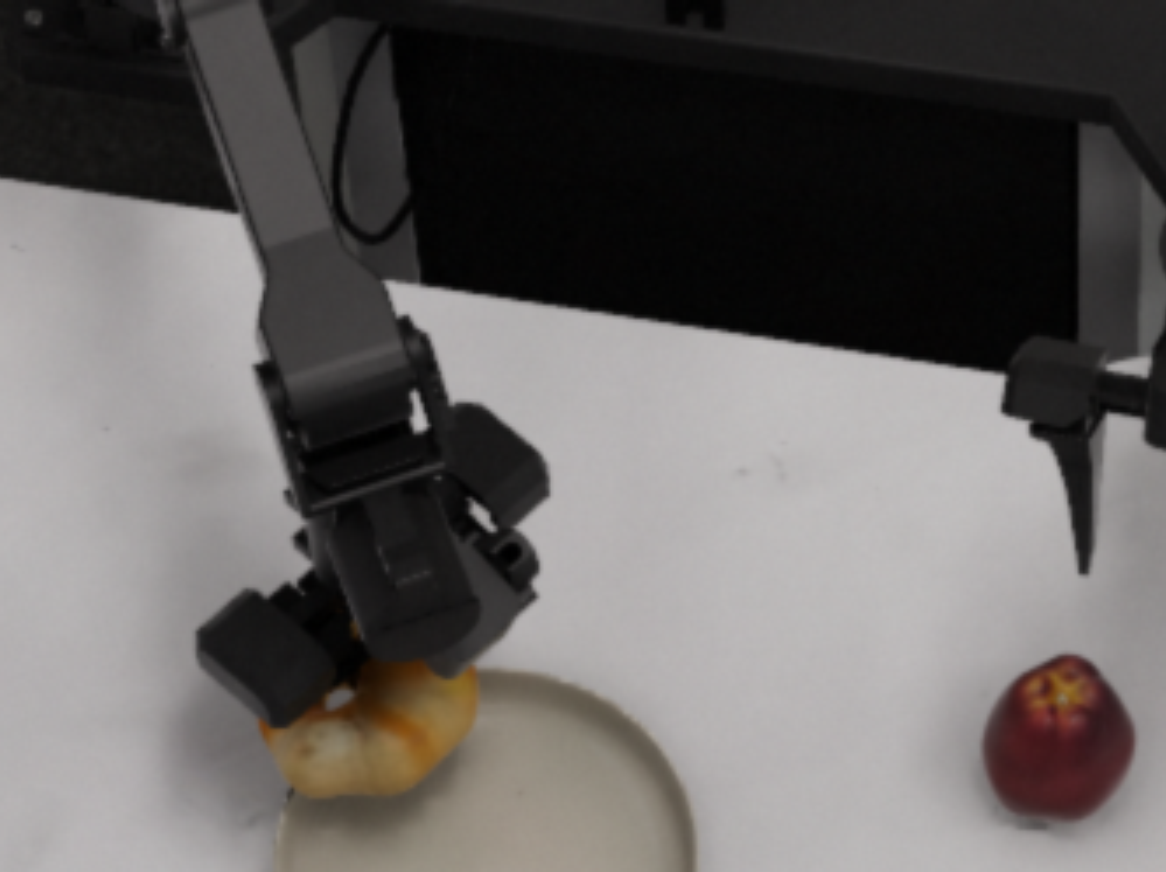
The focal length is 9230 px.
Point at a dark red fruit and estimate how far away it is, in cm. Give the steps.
Position in the image: (1073, 744)
Edge pixels: (998, 803), (1113, 688)
Size in the image = sqrt((1113 - 998)^2 + (803 - 688)^2) = 163 px
Physical size: about 8.3 cm
Distance from the camera = focal length * physical size / size in the image = 9230 * 8.3 / 163 = 470.0 cm
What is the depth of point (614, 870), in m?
4.500
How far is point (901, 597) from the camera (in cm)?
455.4
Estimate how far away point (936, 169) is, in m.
4.824
